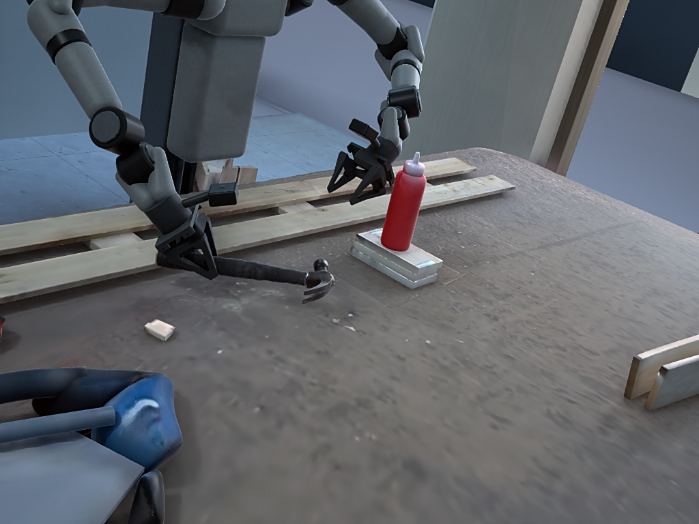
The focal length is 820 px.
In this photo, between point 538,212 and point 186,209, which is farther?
point 538,212

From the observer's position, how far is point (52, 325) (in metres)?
1.136

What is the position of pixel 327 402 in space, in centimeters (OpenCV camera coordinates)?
(-2.9, 19.2, 111.9)

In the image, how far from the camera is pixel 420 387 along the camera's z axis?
3.960 feet

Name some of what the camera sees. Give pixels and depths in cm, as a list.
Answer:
- light pine board [119,263]: 128.2 cm
- red squeeze bottle [409,201]: 147.6 cm
- flat rectangular block [399,270]: 150.5 cm

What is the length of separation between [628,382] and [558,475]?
28.6 cm

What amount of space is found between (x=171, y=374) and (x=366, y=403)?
0.883ft

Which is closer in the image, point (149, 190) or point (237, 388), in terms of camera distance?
point (237, 388)

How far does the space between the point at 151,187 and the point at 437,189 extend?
91.3 centimetres

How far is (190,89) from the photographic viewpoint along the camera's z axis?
1677 millimetres

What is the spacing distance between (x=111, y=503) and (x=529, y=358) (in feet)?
2.525

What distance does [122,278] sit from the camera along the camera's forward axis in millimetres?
1294

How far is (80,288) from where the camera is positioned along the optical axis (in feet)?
4.067

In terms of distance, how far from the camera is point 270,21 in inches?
65.96

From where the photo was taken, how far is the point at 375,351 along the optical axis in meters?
1.270

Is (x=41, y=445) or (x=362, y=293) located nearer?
(x=41, y=445)

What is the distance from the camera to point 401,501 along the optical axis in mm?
970

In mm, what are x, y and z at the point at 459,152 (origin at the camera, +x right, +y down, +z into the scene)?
(323, -321, 2406)
